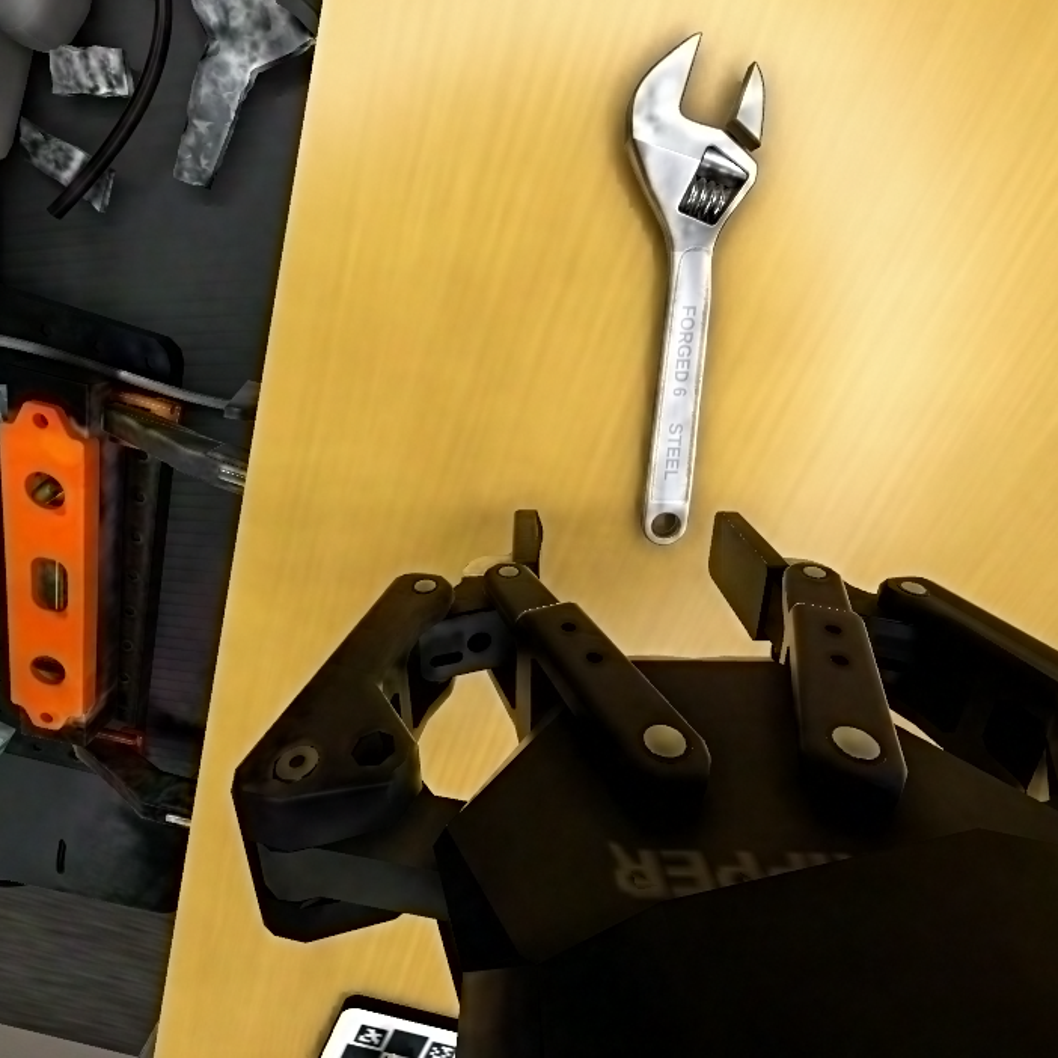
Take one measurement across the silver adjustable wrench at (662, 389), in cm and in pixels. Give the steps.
True size ≈ 12.7 cm
Opposite edges: (646, 536), (694, 120)
Size in the image = √((694 − 646)² + (536 − 120)²) = 419 px
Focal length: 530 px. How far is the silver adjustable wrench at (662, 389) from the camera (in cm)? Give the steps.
Depth = focal length × true size / size in the image = 530 × 12.7 / 419 = 16.1 cm
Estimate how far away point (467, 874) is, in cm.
6.1
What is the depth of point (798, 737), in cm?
7.6
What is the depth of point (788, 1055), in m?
0.030
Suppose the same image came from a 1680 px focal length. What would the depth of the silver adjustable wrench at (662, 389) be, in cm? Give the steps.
Depth = focal length × true size / size in the image = 1680 × 12.7 / 419 = 50.9 cm
